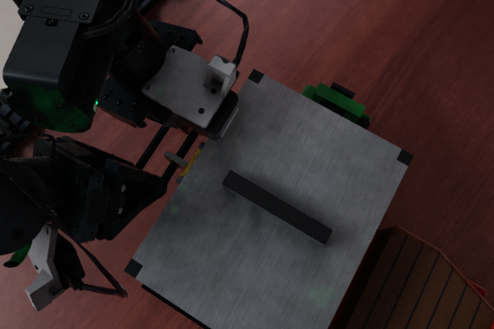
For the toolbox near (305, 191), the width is 0.17 meters.
